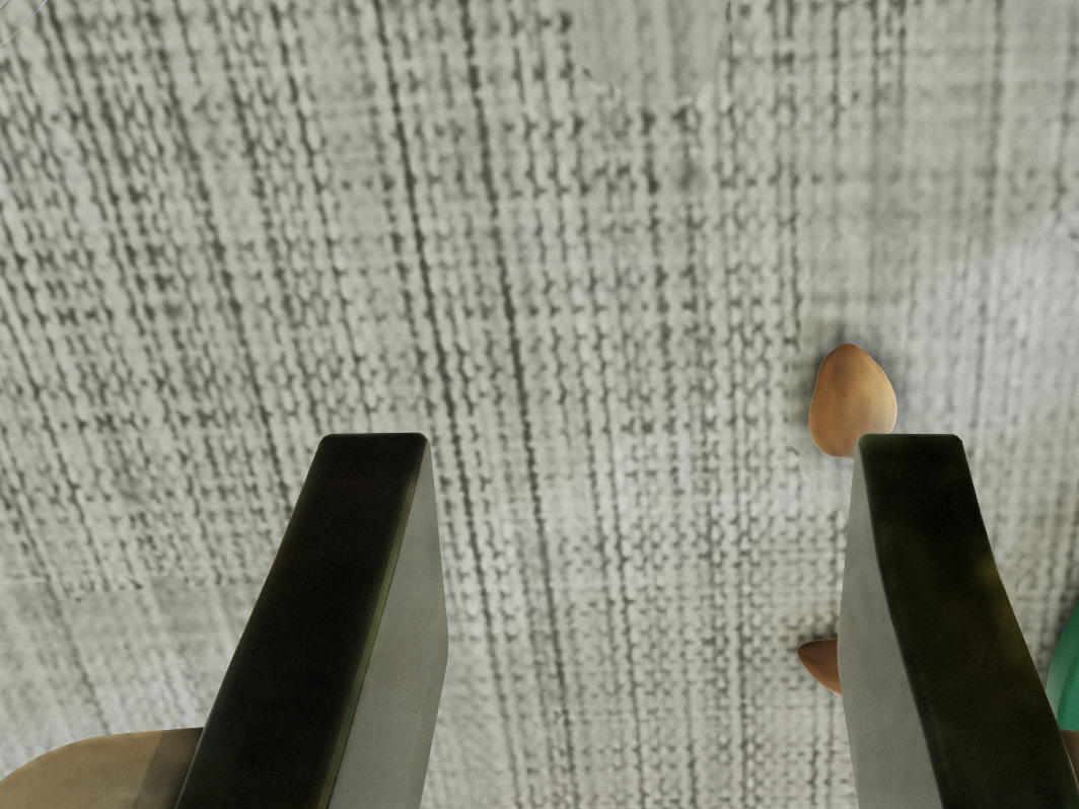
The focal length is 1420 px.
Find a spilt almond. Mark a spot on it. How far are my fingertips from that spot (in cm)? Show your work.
Where the fingertips would meet: at (635, 540), depth: about 10.4 cm
Spilt almond: at (856, 386), depth: about 18.6 cm
Forward = object depth - fingertip depth = 18.6 - 10.4 = 8.2 cm
Right of the fingertips: about 2.8 cm
Down from the fingertips: about -1.2 cm
Distance = sqrt(forward^2 + right^2 + down^2) = sqrt(8.2^2 + 2.8^2 + (-1.2)^2) = 8.7 cm
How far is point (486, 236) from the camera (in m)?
0.180
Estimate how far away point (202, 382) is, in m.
0.192
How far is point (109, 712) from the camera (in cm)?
22.7
